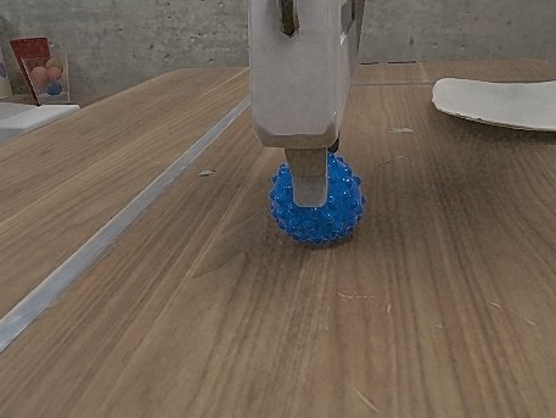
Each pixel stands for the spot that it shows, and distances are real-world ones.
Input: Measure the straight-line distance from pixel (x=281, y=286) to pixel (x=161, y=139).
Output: They're about 342 mm apart.
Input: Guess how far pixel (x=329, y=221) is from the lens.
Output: Its depth is about 296 mm.
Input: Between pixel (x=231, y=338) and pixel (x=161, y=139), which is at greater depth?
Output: Pixel (x=161, y=139), I'd say.
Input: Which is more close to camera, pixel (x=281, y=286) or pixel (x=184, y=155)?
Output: Pixel (x=281, y=286) is in front.
